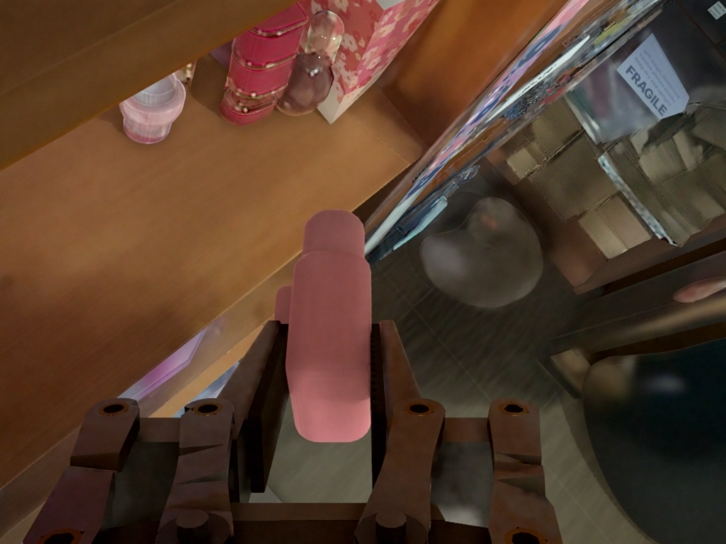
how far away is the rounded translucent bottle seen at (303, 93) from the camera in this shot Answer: 49.3 centimeters.
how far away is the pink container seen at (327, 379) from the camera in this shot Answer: 18.8 centimeters.
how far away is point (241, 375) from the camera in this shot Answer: 16.5 centimeters.
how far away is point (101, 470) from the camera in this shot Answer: 11.6 centimeters.
